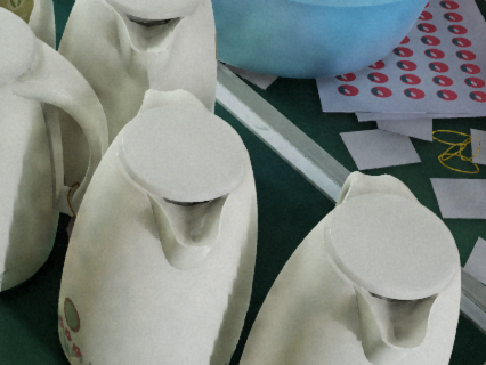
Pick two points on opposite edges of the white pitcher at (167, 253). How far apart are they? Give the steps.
Actual size ≈ 13.1 cm
Endpoints: (69, 239), (254, 267)
Size in pixels = √((254 - 69)² + (267 - 239)²) = 187 px
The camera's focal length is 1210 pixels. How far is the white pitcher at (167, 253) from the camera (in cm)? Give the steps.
Distance = focal length × actual size / size in pixels = 1210 × 13.1 / 187 = 84.8 cm
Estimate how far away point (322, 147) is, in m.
1.130
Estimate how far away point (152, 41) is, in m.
0.900
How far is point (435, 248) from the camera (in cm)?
76.9
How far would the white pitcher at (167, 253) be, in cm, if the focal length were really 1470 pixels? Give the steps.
Distance = focal length × actual size / size in pixels = 1470 × 13.1 / 187 = 103.0 cm
